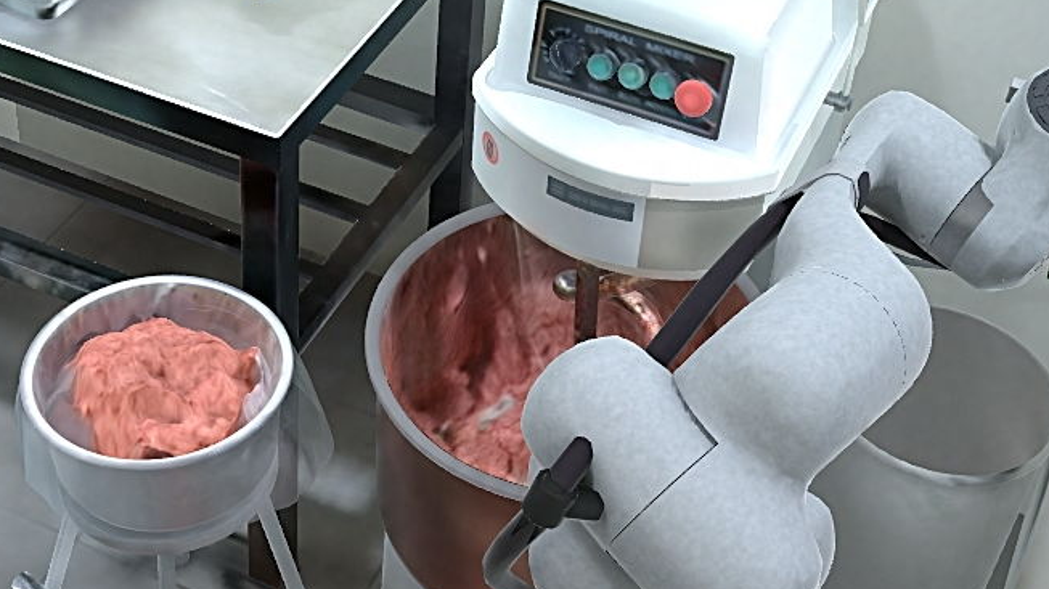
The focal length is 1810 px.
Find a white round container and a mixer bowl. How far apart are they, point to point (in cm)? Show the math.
White round container: at (146, 281), depth: about 211.9 cm
Mixer bowl: at (418, 517), depth: about 200.8 cm
Gap across the image: about 40.8 cm
Depth gap = 211.9 - 200.8 = 11.1 cm
Total distance = sqrt(gap across the image^2 + depth gap^2) = sqrt(40.8^2 + 11.1^2) = 42.3 cm
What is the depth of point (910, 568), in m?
2.234
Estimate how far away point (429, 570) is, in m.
2.044
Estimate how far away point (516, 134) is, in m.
1.898
